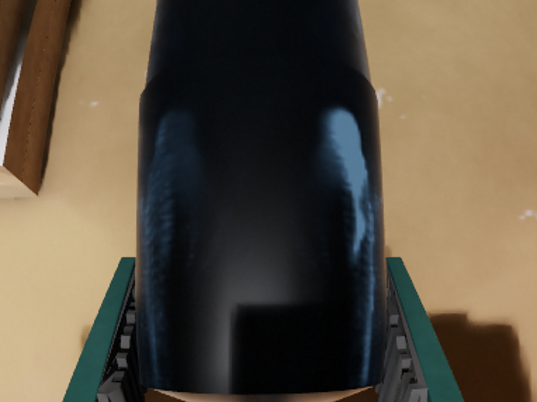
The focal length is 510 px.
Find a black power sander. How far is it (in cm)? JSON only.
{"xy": [269, 217], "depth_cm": 9.7}
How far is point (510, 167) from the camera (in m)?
0.198
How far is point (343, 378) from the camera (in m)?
0.095
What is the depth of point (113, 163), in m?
0.199
